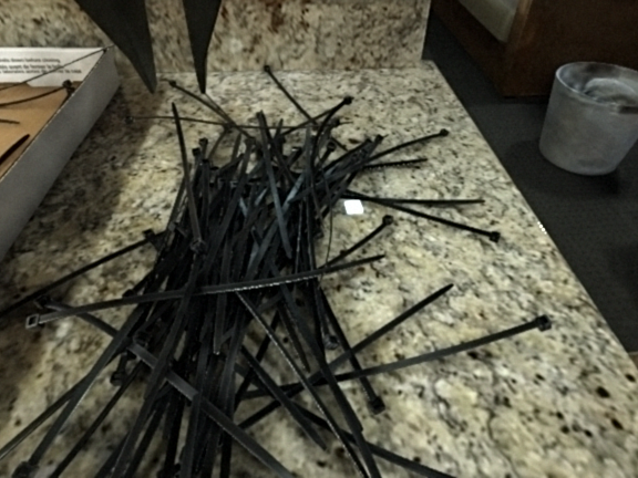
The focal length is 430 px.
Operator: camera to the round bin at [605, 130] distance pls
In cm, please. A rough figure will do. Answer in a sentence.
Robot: The camera sees the round bin at [605, 130] at a depth of 163cm.
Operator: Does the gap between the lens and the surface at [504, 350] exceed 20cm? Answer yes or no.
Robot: Yes.
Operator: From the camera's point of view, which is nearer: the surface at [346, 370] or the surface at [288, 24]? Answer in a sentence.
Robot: In the comparison between the surface at [346, 370] and the surface at [288, 24], the closer to the camera is the surface at [346, 370].
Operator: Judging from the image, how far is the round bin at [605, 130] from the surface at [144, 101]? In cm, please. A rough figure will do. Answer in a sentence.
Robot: The vector from the round bin at [605, 130] to the surface at [144, 101] has a length of 177cm.
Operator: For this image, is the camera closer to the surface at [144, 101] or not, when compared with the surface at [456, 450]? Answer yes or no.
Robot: No.
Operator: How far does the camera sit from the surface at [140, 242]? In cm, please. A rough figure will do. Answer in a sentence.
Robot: The surface at [140, 242] appears at a camera distance of 31cm.
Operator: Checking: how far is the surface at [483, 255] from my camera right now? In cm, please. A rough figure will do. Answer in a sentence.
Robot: The camera's distance to the surface at [483, 255] comes out to 31cm.
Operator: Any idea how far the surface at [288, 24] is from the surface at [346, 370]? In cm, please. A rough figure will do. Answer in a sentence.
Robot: The vector from the surface at [288, 24] to the surface at [346, 370] has a length of 39cm.
